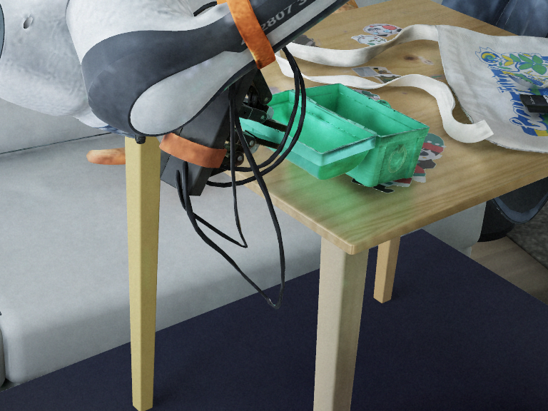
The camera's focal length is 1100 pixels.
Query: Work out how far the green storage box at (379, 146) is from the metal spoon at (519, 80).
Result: 1.1 feet
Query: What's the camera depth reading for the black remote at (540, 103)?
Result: Looks like 4.4 feet.
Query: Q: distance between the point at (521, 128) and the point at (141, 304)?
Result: Looks like 1.9 feet.
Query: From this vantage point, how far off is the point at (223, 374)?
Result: Close to 5.7 feet.
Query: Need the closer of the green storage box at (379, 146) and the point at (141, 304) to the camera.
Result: It looks like the green storage box at (379, 146) is nearer.
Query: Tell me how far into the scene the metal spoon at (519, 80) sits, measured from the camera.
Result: The metal spoon at (519, 80) sits about 4.5 feet away.
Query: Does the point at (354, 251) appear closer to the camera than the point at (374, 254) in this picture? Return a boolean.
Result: True
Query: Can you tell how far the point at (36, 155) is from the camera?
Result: It's roughly 7.5 feet from the lens.
